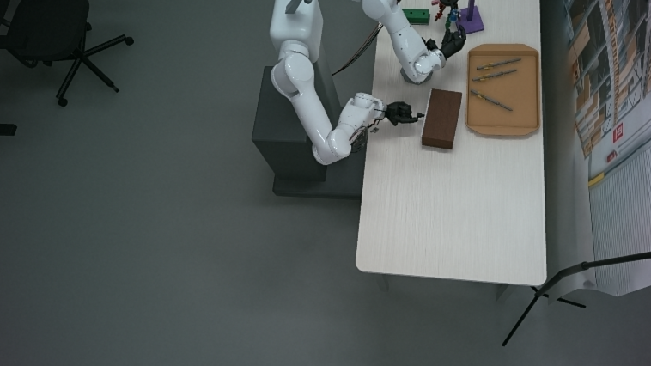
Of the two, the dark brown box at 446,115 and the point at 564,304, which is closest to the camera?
The dark brown box at 446,115.

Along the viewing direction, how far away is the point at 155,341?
10 ft.

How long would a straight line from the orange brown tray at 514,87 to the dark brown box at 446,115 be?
1 ft.

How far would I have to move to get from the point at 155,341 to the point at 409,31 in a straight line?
7 ft.

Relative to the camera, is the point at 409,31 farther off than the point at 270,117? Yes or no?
No.

